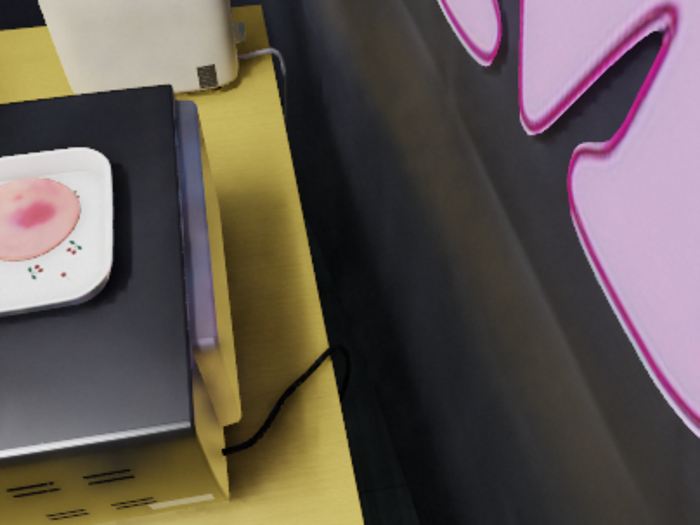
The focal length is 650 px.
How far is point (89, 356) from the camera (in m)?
0.45
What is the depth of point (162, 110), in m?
0.57
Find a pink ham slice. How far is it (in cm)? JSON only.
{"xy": [47, 222], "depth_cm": 49.9}
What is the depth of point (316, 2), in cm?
91.6
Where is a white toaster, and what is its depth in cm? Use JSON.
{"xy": [116, 38], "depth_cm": 77.9}
